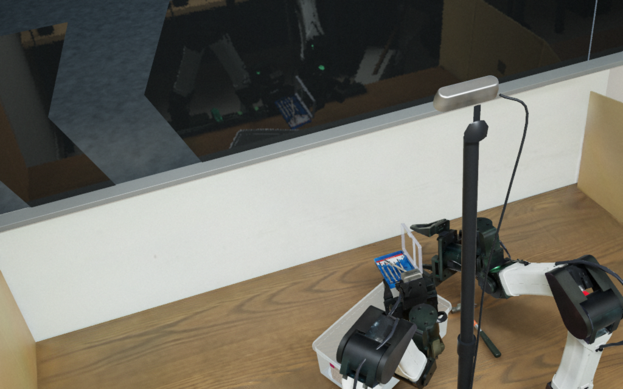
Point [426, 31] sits 181 cm from the camera.
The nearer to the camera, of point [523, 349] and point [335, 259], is point [523, 349].
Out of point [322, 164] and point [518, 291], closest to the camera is point [518, 291].
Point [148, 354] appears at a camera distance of 184 cm.
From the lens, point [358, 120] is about 189 cm away.
